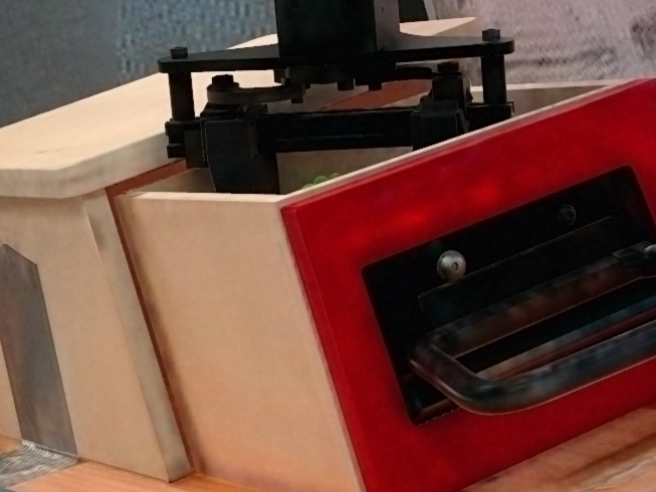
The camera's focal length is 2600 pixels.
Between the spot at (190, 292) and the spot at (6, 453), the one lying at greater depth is the spot at (6, 453).
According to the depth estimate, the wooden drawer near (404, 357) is 674 millimetres from the camera.
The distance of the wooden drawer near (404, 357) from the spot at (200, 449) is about 119 millimetres.
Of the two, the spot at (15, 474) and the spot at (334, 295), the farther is the spot at (15, 474).
